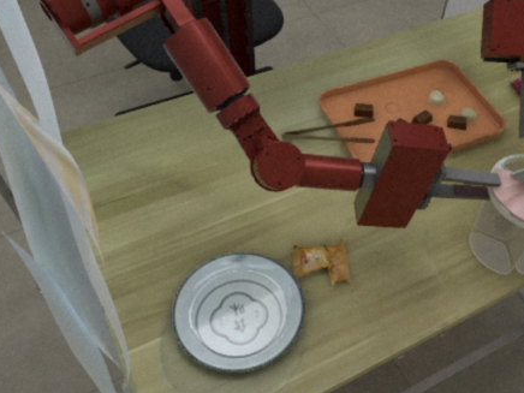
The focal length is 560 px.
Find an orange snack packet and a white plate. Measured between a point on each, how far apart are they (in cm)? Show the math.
Orange snack packet: pixel (304, 262), depth ≈ 82.5 cm
White plate: pixel (234, 317), depth ≈ 77.8 cm
Offset across the image ≈ 12.0 cm
Depth offset = 82.5 − 77.8 = 4.7 cm
Distance = √(offset across the image² + depth offset²) = √(12.0² + 4.7²) = 12.9 cm
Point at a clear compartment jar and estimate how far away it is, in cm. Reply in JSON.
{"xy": [522, 219], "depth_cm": 74.0}
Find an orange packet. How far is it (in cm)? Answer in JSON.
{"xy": [339, 260], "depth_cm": 84.0}
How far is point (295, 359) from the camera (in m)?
0.754
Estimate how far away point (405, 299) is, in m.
0.821
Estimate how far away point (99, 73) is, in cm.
214.2
